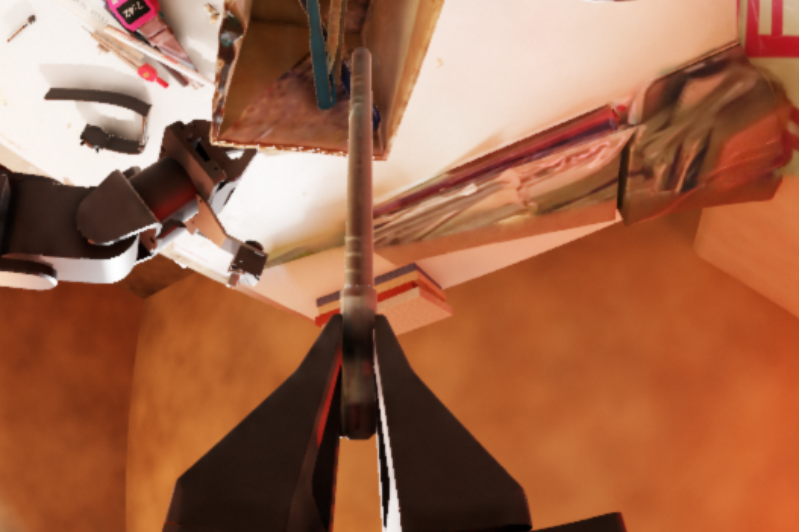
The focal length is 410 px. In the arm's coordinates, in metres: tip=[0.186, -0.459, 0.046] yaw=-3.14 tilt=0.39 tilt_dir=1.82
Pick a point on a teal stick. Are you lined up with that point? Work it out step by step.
Teal stick: pixel (323, 87)
Going straight down, the gripper lands at: (358, 319)
Error right in the image: about -0.009 m
Error up in the image: about -0.037 m, after correcting for the viewing angle (in raw pixels, the point is above the landing spot)
Image right, in the arm's axes = (cos(yaw), sin(yaw)) = (cos(-3.14), sin(-3.14)) = (-1.000, -0.002)
Image up, in the arm's axes = (-sin(yaw), cos(yaw)) = (0.002, -1.000)
Move = error right * image right + error up * image up = -0.009 * (-1.000, -0.002) + (-0.037) * (0.002, -1.000) = (0.009, 0.037) m
New position = tip + move = (0.186, -0.459) + (0.009, 0.037) = (0.195, -0.422) m
Length of the move = sqrt(0.009^2 + 0.037^2) = 0.038 m
Lined up (within 0.02 m)? 0.038 >= 0.02, so no
